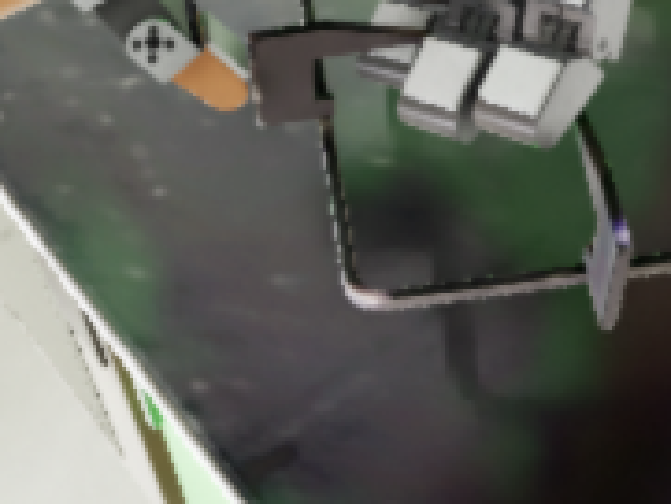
The Euclidean distance from the surface at [476, 502] to the surface at [202, 242] measures 16.3 cm.
Along the camera's viewing axis, the surface at [50, 413] is 151.1 cm out.
The scene depth at the surface at [350, 201] is 68.4 cm.
The segment joining the surface at [50, 413] and the surface at [350, 201] has a length of 89.4 cm.
As for the surface at [502, 124] and the surface at [465, 264], the farther away is the surface at [465, 264].
The estimated depth of the surface at [476, 502] from the camera is 62.3 cm.
The estimated depth of the surface at [391, 487] from the camera is 62.6 cm.
The direct distance between the surface at [465, 264] and the surface at [391, 487] works out to 10.4 cm.
